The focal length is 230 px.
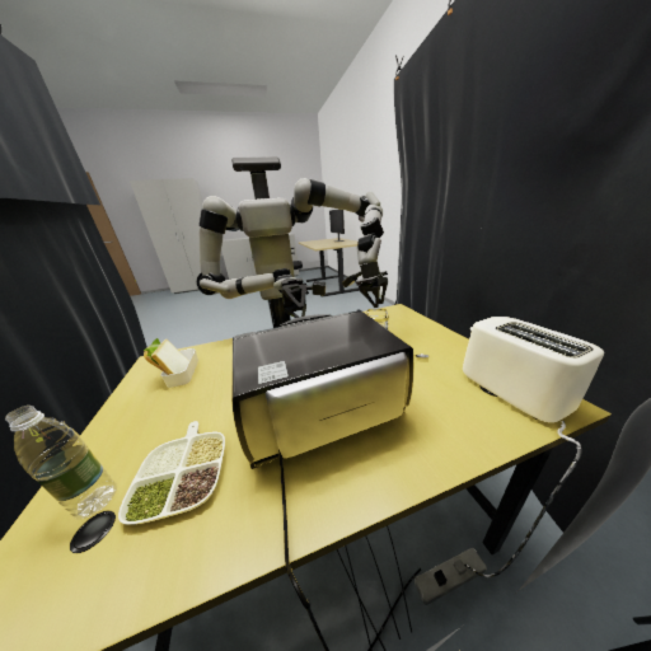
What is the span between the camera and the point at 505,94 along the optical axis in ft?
3.198

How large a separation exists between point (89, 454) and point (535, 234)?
1.528 m

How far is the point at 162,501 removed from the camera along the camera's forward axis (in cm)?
41.5

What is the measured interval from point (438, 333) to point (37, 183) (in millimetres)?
1922

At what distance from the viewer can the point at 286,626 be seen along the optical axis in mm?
726

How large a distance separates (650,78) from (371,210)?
756 millimetres

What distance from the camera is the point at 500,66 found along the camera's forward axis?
963mm

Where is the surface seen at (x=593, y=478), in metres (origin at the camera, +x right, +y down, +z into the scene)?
(0.881, 0.504, 0.762)

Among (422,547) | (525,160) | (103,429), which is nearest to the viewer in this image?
(103,429)

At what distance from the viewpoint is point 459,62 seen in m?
1.135

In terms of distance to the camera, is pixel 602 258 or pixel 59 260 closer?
pixel 602 258

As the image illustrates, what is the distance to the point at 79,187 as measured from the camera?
1.357 meters

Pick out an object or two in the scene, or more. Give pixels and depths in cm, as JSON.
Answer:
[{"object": "white toaster", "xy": [511, 346], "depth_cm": 52.1}, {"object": "clear water bottle", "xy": [66, 465], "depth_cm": 36.6}, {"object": "electric oven", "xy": [343, 383], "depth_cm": 41.2}, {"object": "sandwich", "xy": [173, 360], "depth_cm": 74.5}, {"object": "black oven power cord", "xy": [301, 598], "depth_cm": 28.7}]

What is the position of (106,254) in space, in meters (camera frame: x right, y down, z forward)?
(-1.509, -0.486, 1.592)

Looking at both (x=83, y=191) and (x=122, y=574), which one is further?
(x=83, y=191)

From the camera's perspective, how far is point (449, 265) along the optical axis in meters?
1.503

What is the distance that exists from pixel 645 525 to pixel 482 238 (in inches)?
52.39

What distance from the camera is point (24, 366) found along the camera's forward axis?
92.4 cm
